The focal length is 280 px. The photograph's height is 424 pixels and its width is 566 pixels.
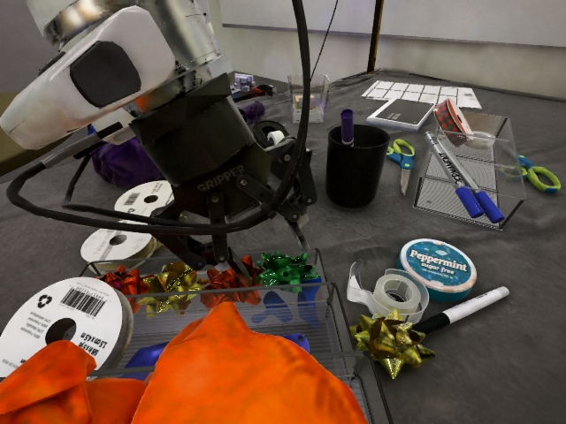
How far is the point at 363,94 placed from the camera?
900mm

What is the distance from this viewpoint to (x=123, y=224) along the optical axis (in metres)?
0.160

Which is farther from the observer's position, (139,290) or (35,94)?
(139,290)

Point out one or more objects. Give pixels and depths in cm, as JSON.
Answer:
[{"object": "white pen", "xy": [456, 314], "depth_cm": 27.6}, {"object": "black cup", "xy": [372, 143], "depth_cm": 42.7}, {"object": "plaid ribbon spool", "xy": [445, 117], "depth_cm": 54.8}, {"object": "round teal tin", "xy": [447, 274], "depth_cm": 30.5}]

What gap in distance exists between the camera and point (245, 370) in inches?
5.01

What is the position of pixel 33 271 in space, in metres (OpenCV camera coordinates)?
(-0.302, 0.072, 0.345)

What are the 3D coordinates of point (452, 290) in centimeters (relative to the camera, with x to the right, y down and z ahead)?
(17.2, 7.9, 28.9)

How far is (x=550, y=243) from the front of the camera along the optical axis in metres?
0.368

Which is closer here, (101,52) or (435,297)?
(101,52)

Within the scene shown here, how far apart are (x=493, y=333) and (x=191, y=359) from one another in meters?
0.284

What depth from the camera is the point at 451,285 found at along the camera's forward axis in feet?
0.961

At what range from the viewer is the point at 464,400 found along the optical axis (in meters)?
0.227

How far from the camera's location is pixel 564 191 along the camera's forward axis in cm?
46.1

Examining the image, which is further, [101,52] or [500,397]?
[500,397]

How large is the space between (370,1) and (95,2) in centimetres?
130.1

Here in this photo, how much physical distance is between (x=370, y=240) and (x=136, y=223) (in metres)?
0.311

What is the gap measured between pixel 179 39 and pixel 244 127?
0.071 metres

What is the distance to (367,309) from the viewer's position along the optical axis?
11.64 inches
